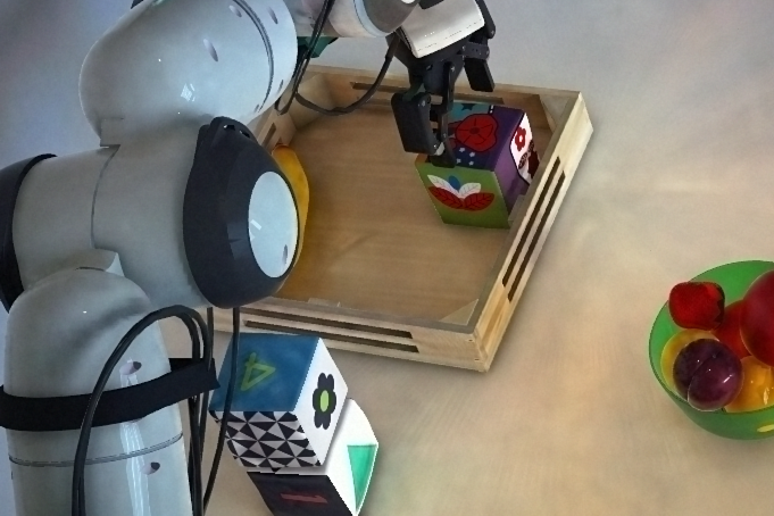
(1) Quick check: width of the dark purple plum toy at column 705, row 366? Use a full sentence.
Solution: The width of the dark purple plum toy at column 705, row 366 is 0.06 m.
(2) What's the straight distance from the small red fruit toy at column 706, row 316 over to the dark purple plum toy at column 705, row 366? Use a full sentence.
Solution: Going straight from the small red fruit toy at column 706, row 316 to the dark purple plum toy at column 705, row 366 covers 0.08 m.
